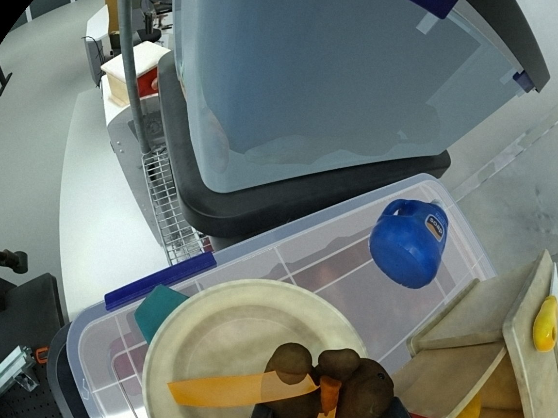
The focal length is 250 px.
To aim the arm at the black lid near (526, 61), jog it 23.7 cm right and 27.7 cm up.
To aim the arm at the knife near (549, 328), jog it 15.0 cm right and 1.6 cm up.
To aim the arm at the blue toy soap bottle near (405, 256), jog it 7.1 cm right and 6.6 cm up.
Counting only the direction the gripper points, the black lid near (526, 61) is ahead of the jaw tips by 5.2 cm.
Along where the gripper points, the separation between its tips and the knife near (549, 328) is 1.7 cm.
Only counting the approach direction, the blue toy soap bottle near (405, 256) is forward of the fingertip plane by 10.4 cm.
